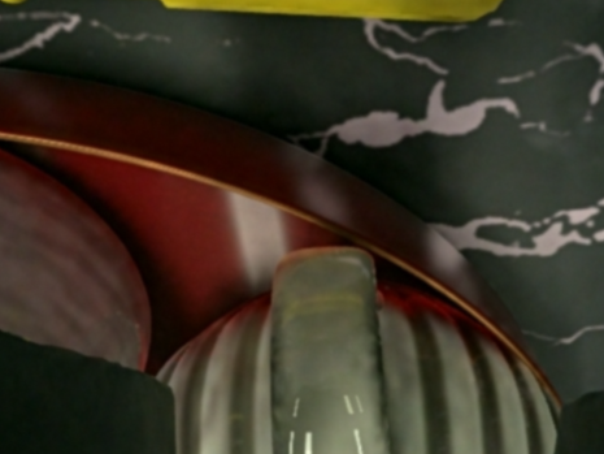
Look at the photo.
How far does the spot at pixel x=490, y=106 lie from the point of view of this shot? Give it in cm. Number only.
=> 16.6
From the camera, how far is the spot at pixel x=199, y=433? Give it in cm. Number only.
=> 15.8
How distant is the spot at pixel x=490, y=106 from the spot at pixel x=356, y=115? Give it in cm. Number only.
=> 2.6
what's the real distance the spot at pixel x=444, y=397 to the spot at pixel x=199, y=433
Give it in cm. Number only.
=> 4.5
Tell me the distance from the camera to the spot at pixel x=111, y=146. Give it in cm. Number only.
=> 13.9
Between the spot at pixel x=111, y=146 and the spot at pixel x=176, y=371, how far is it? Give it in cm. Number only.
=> 5.5
